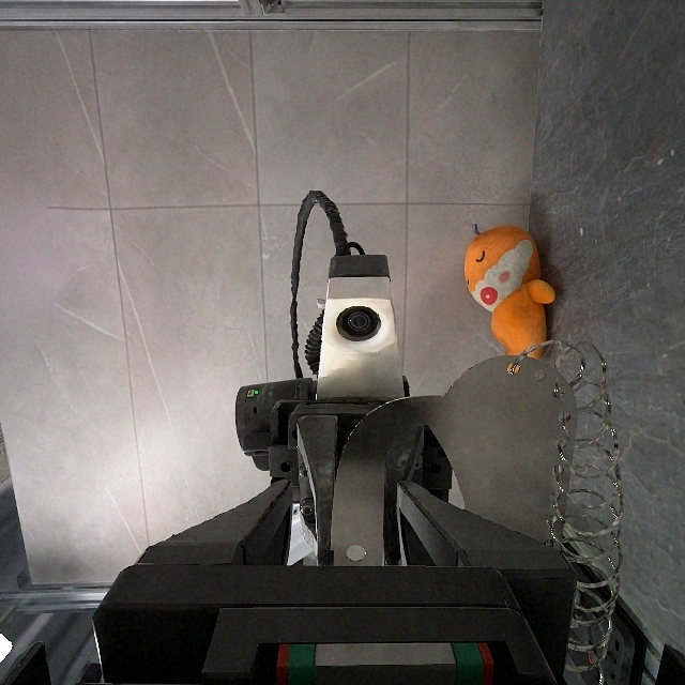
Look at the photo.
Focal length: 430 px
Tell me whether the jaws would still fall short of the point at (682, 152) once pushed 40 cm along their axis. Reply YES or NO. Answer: NO
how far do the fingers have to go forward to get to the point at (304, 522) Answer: Along the gripper's pointing direction, the point at (304, 522) lies ahead of the fingertips by 5.4 cm.
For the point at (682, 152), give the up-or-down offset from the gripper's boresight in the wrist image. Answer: Looking through the wrist camera, the vertical separation between the gripper's forward line and the point at (682, 152) is 16.1 cm up.
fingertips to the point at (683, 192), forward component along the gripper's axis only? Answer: In the pointing direction, the distance still to close between the jaws and the point at (683, 192) is 24.8 cm.
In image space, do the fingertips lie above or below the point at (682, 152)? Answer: The fingertips appear below the point at (682, 152) in the photo.
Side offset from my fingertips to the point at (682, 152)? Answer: To line the gripper up with the point at (682, 152), it needs to move 28.9 cm to the right.
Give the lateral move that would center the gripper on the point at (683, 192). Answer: Seen from the wrist camera, the point at (683, 192) is offset from the fingertips by 29.0 cm to the right.
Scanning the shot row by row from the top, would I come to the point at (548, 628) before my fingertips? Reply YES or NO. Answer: NO.
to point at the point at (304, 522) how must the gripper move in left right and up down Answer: Centering the claw on the point at (304, 522) means moving it 2.1 cm to the left and 5.2 cm down.
